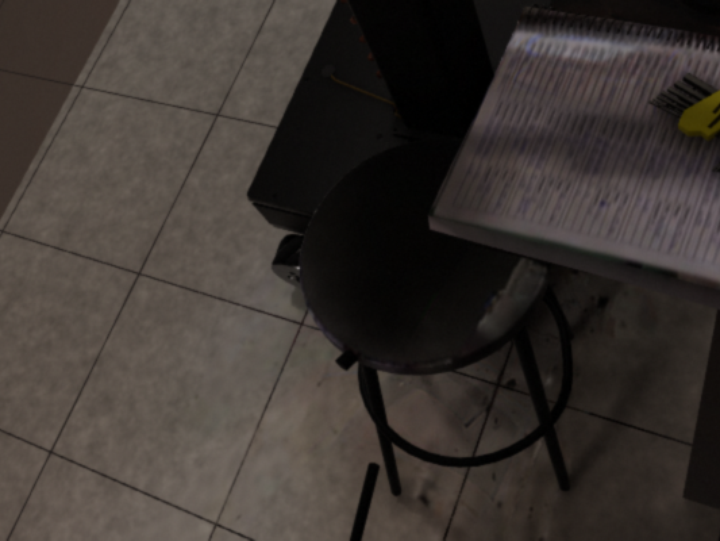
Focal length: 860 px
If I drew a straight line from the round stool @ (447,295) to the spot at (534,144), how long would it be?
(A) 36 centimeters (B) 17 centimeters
(A)
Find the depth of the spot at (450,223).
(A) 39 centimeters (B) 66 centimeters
(B)
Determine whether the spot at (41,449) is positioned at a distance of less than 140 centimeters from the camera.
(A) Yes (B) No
(B)
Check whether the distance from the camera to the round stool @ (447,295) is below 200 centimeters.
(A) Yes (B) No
(A)
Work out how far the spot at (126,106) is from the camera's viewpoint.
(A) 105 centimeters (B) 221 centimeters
(B)
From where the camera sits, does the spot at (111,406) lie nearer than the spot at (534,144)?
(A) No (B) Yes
(A)
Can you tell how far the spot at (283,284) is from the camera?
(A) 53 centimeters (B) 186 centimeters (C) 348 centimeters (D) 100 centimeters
(B)
